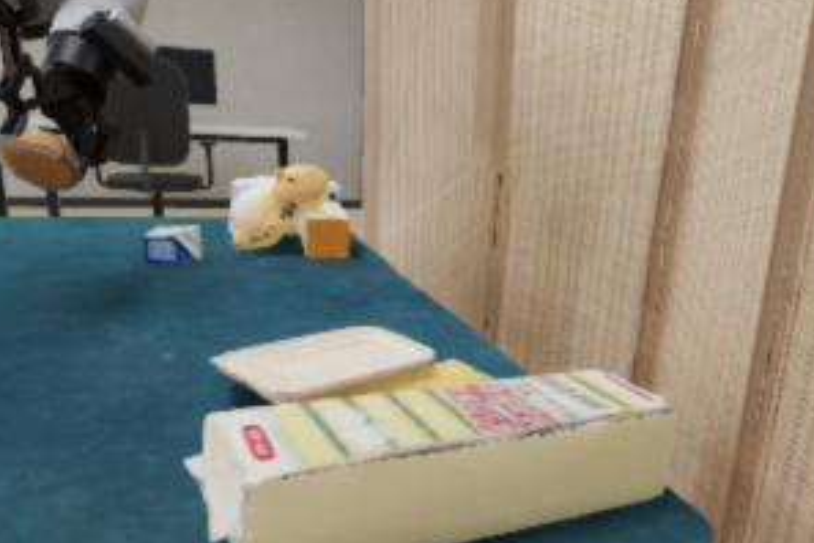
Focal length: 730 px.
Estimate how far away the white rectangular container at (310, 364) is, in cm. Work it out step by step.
Physical size: about 19.3 cm
Edges: (235, 380), (422, 342)
Size in pixels = sqrt((422 - 235)^2 + (380 - 342)^2) = 191 px
Depth = focal length * physical size / size in pixels = 730 * 19.3 / 191 = 73.8 cm
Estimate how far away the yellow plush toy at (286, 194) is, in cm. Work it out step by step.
Physical size: about 19.4 cm
Edges: (233, 238), (317, 170)
Size in pixels = sqrt((317 - 233)^2 + (238 - 170)^2) = 108 px
Depth = focal length * physical size / size in pixels = 730 * 19.4 / 108 = 131.1 cm
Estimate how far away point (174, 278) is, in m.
1.081
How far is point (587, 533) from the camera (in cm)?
49.9
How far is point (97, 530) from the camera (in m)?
0.466
